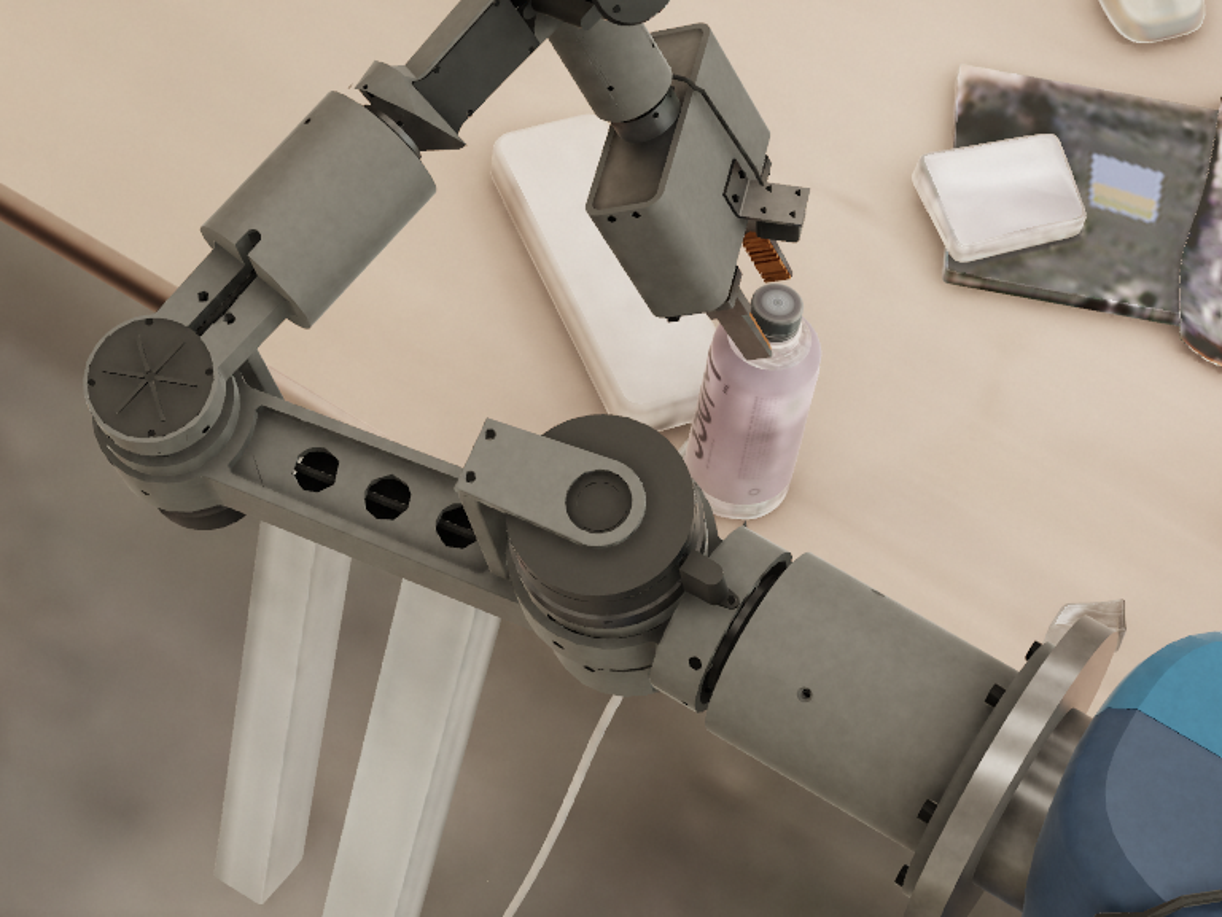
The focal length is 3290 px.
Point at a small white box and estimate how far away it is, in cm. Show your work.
Pixel: (969, 196)
Endpoints: (927, 212), (1073, 177)
Span in pixels = √((1073 − 927)² + (212 − 177)²) = 150 px
Real span ≈ 9.7 cm
Distance from the camera = focal length × real span / span in pixels = 3290 × 9.7 / 150 = 212.8 cm
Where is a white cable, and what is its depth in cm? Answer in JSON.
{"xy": [570, 793], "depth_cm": 206.8}
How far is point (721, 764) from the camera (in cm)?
274.3
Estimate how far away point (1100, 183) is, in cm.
213.8
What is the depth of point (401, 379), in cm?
200.5
